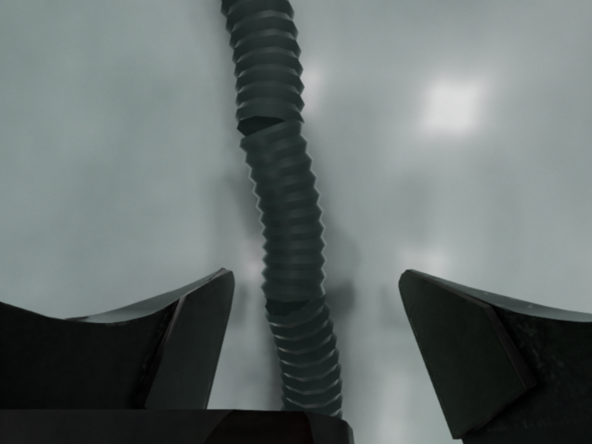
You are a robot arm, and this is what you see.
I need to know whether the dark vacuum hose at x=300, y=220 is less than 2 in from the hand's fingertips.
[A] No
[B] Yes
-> B
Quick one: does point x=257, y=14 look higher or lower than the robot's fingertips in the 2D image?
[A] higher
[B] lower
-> A
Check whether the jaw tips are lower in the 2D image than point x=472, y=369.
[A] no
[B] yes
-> A
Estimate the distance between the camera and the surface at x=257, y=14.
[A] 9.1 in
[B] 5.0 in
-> B
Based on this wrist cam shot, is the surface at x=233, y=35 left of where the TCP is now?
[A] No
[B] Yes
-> B
